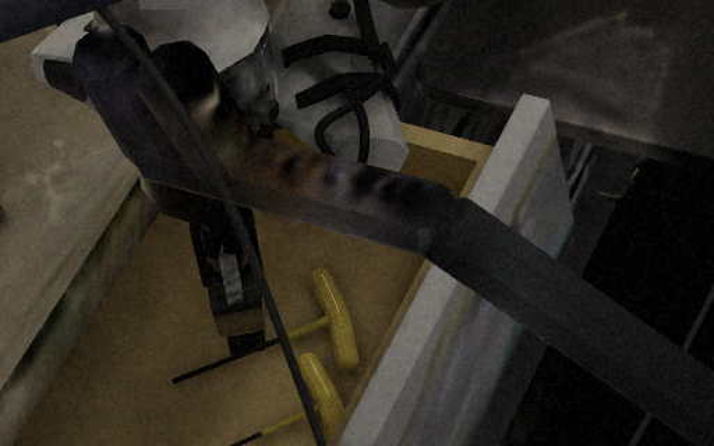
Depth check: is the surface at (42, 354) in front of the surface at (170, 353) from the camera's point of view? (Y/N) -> Y
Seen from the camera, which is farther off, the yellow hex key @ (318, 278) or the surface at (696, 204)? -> the surface at (696, 204)
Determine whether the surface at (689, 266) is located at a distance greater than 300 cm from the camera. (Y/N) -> N
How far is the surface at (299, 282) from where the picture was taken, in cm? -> ~111.6 cm
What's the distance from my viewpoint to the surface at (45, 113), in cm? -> ~102.8 cm
